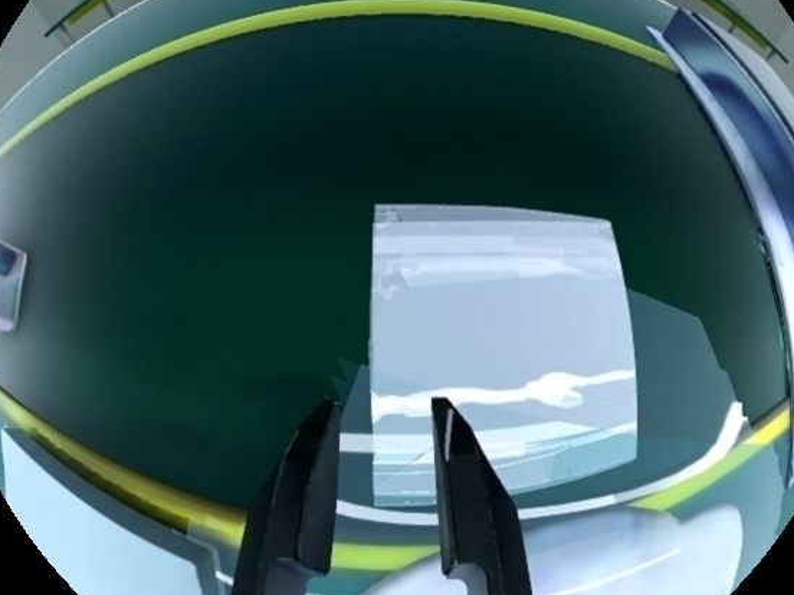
the clear plastic bag @ x=586, y=247 position wrt fingertips	9.1 cm right, then 2.8 cm up, then 6.0 cm forward
approach-axis distance from fingertips to the surface at x=466, y=32	20.3 cm
the surface at x=683, y=246 vertical displacement from end effector boresight, wrist camera	2.7 cm up
